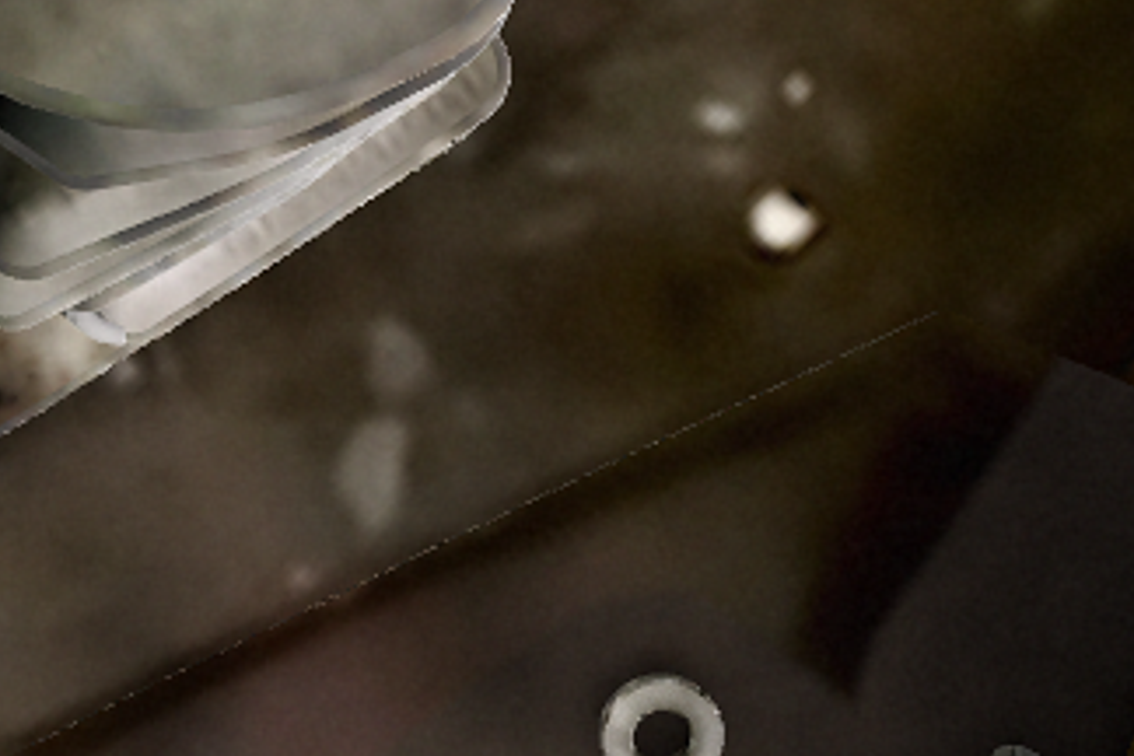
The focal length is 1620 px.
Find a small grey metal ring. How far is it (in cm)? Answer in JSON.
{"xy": [624, 708], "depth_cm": 19.8}
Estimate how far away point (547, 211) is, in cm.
19.2
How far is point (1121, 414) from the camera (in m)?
0.195
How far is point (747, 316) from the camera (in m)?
0.194
